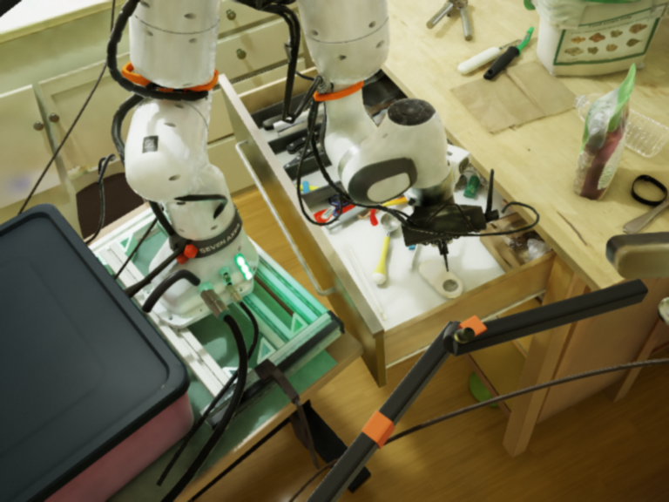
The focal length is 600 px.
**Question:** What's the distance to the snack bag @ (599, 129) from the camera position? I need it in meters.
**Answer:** 0.925 meters

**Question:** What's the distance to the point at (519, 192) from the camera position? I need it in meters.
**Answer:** 1.050 meters

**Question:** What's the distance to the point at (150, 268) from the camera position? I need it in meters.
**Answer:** 1.074 meters

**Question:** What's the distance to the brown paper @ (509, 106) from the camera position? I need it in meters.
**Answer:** 1.193 meters

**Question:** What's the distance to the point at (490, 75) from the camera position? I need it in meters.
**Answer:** 1.244 meters

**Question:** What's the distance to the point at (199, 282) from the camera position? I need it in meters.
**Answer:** 1.011 meters

